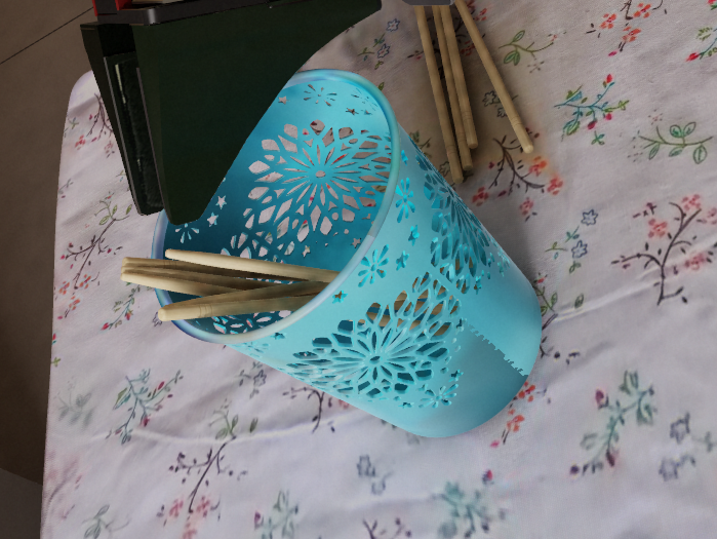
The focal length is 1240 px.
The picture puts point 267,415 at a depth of 27 inches.
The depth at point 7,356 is 62 inches.
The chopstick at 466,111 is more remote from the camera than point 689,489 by 7 inches.
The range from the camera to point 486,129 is 27 inches.
